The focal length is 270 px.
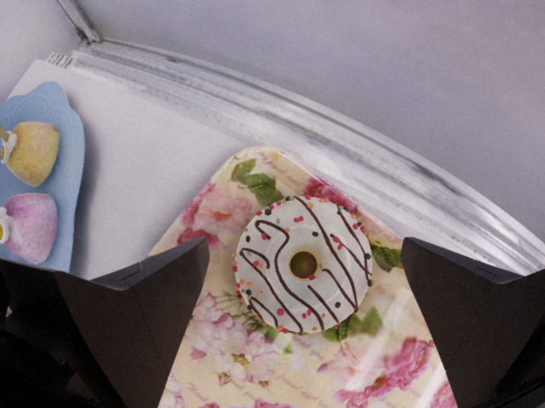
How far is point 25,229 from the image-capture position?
12.6cm

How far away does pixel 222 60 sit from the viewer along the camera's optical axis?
24.1 centimetres

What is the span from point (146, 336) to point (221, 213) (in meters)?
0.096

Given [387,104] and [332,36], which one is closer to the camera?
[332,36]

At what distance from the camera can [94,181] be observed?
0.167 m

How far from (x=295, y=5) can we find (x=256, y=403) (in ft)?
0.808

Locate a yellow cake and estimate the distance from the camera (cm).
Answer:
[29, 153], 14.1 cm

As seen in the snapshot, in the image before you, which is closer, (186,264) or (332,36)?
(186,264)

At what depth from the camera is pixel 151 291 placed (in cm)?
6.5

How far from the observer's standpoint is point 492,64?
99 millimetres

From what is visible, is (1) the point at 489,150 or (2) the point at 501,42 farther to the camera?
(1) the point at 489,150

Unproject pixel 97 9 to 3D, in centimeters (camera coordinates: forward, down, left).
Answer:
(22.4, -24.6, 22.1)

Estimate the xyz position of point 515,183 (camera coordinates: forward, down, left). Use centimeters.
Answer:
(16.0, -1.8, -20.4)

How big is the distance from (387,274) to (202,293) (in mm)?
106

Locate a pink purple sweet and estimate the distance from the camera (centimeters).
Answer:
(24, 218), 12.5 centimeters

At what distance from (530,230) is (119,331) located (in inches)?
13.30

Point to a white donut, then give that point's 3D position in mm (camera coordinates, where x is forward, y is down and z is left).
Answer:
[274, 282], at (115, 35, -1)

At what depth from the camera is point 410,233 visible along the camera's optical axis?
149 mm

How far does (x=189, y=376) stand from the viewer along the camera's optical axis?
130 millimetres

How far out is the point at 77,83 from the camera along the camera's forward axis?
0.643 ft
